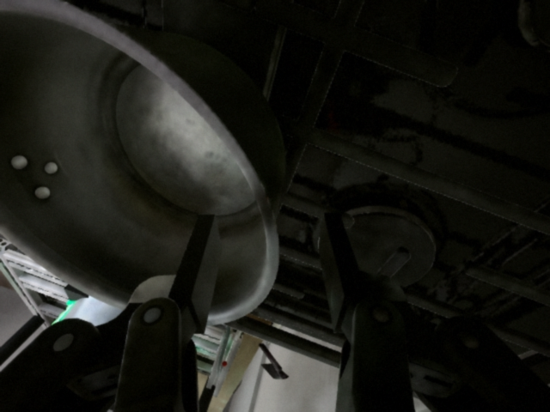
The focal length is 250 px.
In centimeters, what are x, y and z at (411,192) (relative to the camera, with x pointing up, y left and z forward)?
(1.2, -12.0, 21.9)

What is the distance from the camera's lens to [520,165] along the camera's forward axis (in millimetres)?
189

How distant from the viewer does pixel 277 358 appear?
1620 mm

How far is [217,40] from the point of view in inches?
6.23

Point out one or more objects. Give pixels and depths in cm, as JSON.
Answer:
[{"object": "stove grate", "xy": [414, 63], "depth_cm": 11.8}]

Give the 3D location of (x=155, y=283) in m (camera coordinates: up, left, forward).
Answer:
(-0.024, 0.037, 0.077)

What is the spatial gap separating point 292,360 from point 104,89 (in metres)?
1.443

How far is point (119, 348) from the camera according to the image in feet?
0.203

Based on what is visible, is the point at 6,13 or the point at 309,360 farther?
the point at 309,360

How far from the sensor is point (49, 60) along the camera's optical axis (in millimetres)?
113

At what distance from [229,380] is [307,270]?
59.3 centimetres

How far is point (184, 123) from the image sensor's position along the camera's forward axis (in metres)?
0.157

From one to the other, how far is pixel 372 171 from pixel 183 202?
0.162 metres

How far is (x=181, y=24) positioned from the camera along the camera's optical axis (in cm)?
15.7

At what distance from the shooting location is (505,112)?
0.553 ft

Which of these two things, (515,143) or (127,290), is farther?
(515,143)

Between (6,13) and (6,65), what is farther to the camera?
(6,65)

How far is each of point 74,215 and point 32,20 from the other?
0.377 feet
